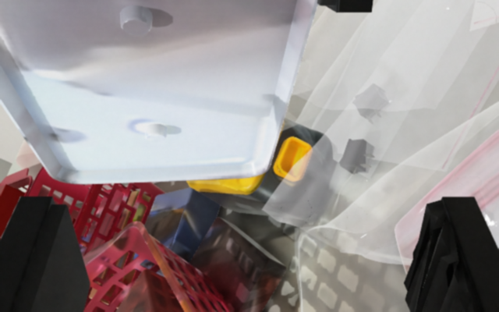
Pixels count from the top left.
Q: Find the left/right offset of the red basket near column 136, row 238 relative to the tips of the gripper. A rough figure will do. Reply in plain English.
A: Laterally, the red basket near column 136, row 238 lies away from the gripper tips by 8 cm left.
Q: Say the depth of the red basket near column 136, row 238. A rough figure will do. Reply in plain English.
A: From the lens, the red basket near column 136, row 238 is about 40 cm away.
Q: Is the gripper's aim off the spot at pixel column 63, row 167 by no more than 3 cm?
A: nope
